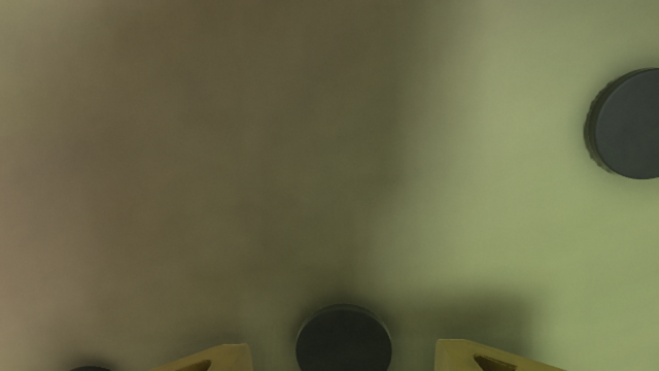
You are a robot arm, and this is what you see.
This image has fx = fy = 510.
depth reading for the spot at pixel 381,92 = 8.9cm
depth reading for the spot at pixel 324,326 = 9.9cm
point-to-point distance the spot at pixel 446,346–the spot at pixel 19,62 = 8.9cm
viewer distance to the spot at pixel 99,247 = 9.9cm
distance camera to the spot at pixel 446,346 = 8.5cm
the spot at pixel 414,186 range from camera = 9.4cm
